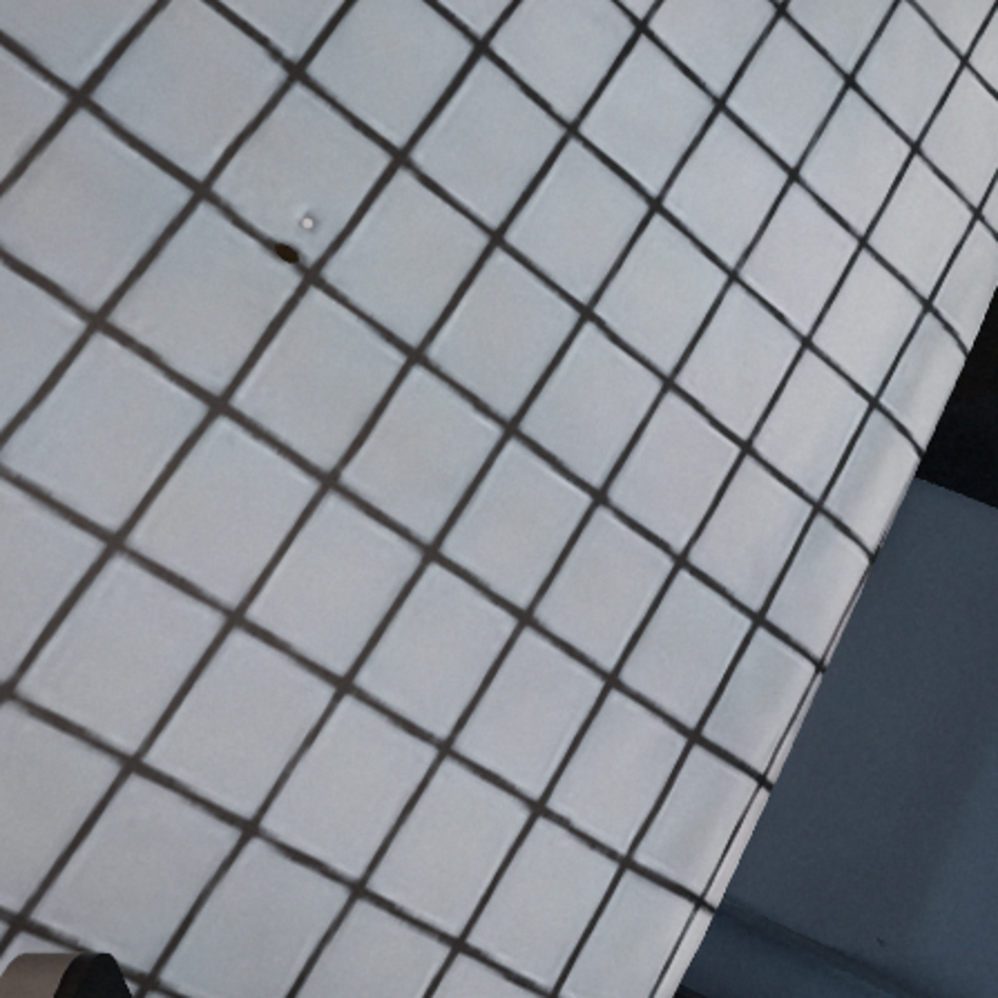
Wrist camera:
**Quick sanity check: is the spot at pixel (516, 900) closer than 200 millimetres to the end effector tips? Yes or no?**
No.

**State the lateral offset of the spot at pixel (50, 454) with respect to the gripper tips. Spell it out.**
Left by one hundred sixty-three millimetres.

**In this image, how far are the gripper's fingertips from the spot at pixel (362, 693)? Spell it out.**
Two hundred eighty-two millimetres.

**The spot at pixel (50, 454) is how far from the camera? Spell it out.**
Three hundred forty-nine millimetres.

